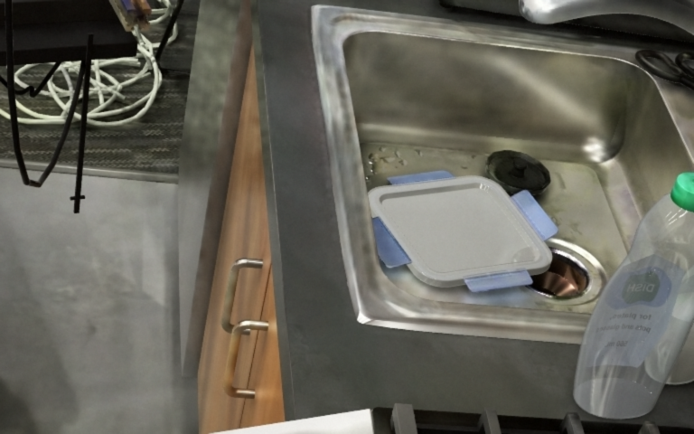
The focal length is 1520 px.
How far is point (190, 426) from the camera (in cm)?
237.0
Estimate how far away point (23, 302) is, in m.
2.533
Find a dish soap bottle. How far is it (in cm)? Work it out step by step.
Pixel: (652, 302)
Endpoints: (602, 289), (689, 332)
Size in pixels = sqrt((689 - 602)**2 + (332 - 289)**2) = 97 px
Real size ~ 8.0 cm
Distance from the camera = focal length * real size / size in pixels = 1520 * 8.0 / 97 = 125.4 cm
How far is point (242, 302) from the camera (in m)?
1.802
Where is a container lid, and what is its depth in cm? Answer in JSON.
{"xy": [478, 227], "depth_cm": 164.4}
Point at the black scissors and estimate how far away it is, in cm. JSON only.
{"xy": [679, 64], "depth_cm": 174.6}
